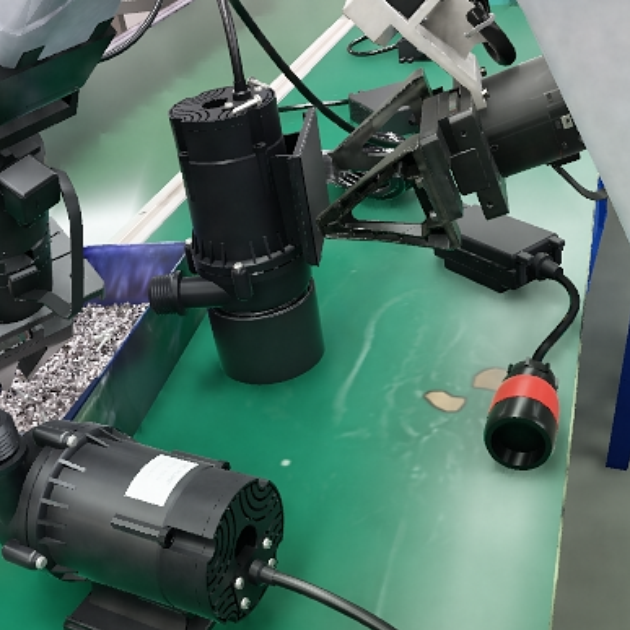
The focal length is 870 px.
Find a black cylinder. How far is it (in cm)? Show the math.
Position in the image: (261, 337)
Edge pixels: (218, 353), (320, 321)
Size in pixels = √((320 − 218)² + (353 − 321)²) = 107 px
True size ≈ 7.2 cm
Depth = focal length × true size ÷ size in pixels = 870 × 7.2 ÷ 107 = 58.5 cm
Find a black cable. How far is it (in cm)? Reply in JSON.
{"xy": [288, 580], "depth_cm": 37.8}
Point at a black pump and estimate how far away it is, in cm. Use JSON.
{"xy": [264, 233], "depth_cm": 52.2}
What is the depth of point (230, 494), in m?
0.37
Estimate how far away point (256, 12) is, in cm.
161.6
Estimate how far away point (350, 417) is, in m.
0.53
